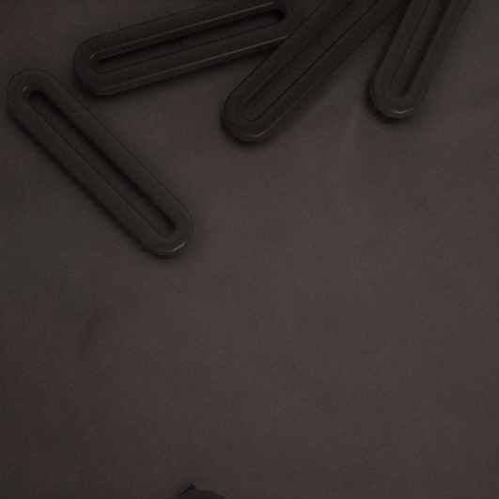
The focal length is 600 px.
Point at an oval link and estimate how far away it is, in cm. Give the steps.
Position in the image: (111, 149)
Endpoints: (13, 75), (186, 247)
Span in pixels = √((186 - 13)² + (247 - 75)²) = 244 px
Real span ≈ 6.0 cm
Depth = focal length × real span / span in pixels = 600 × 6.0 / 244 = 14.8 cm
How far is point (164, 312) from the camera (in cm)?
15.4
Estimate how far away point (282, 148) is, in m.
0.155
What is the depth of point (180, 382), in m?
0.155
